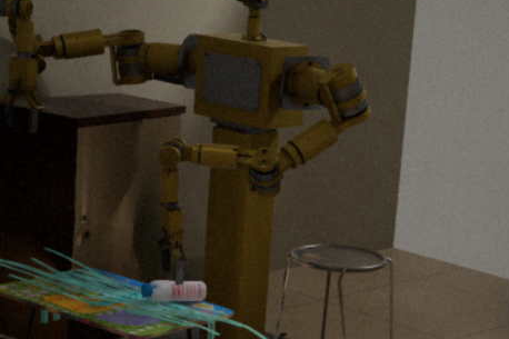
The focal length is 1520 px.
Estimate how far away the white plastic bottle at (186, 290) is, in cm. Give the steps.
Physical span ≈ 16.5 cm
Endpoints: (152, 290), (206, 290)
Span in pixels = 206 - 152 = 54 px
Depth = focal length × physical span / span in pixels = 1520 × 16.5 / 54 = 464.4 cm
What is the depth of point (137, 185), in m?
4.967
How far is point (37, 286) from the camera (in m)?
4.492
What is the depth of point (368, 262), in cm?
445.5
